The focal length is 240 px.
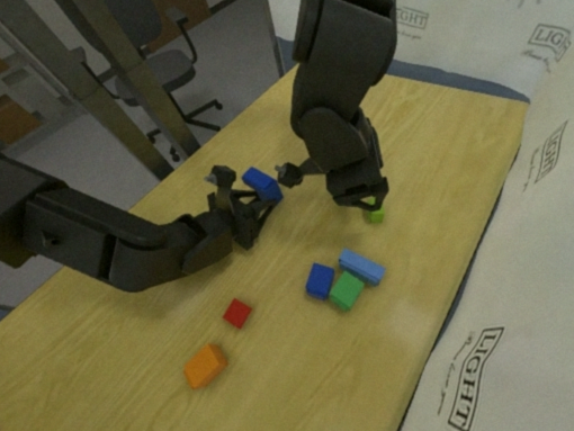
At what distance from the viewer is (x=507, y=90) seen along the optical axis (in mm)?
521

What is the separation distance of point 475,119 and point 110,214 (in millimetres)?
663

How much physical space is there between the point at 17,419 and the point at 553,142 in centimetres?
82.1

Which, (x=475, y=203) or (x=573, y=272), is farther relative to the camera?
(x=475, y=203)

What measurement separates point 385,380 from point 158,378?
0.309 metres

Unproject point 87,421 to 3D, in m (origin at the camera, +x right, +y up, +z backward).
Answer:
(-0.270, -0.278, -0.358)

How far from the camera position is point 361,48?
17.8 centimetres

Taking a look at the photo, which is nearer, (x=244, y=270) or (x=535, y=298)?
(x=535, y=298)

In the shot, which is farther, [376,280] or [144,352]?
[144,352]

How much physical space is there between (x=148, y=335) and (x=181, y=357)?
7.1 centimetres

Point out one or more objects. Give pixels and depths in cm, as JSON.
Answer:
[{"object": "blue toy brick", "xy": [268, 183], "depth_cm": 42.6}, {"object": "red brick", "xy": [241, 311], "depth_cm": 37.5}, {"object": "light blue brick", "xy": [364, 272], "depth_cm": 35.1}, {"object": "orange brick", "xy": [215, 364], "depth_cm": 33.1}]

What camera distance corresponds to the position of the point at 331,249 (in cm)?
40.9

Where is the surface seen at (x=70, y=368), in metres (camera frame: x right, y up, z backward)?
(-0.331, -0.232, -0.400)

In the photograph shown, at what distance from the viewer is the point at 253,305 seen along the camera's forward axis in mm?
390

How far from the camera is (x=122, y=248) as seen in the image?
0.285 meters

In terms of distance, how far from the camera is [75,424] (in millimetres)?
359

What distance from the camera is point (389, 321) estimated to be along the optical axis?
34.1cm

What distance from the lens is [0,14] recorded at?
0.331 metres
